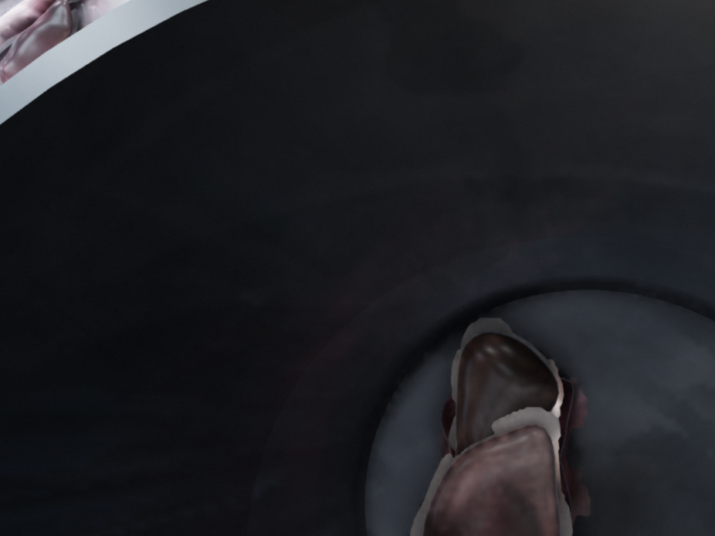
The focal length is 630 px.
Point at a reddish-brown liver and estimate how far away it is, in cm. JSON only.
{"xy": [494, 533], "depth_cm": 21.7}
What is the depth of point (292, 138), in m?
0.131
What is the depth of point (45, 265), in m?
0.126
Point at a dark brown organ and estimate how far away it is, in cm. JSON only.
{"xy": [488, 395], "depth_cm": 24.7}
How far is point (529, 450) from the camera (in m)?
0.226
